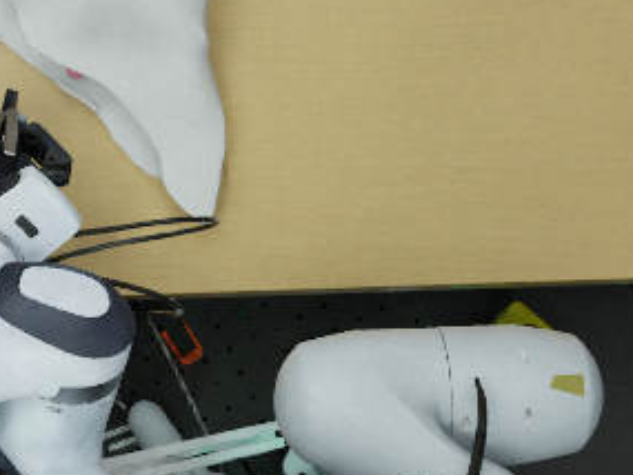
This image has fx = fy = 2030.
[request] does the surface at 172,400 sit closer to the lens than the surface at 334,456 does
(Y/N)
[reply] N.
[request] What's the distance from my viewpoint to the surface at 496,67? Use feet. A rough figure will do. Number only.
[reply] 6
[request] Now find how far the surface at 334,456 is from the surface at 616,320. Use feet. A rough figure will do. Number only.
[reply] 2
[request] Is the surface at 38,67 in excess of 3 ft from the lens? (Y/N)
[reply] Y.
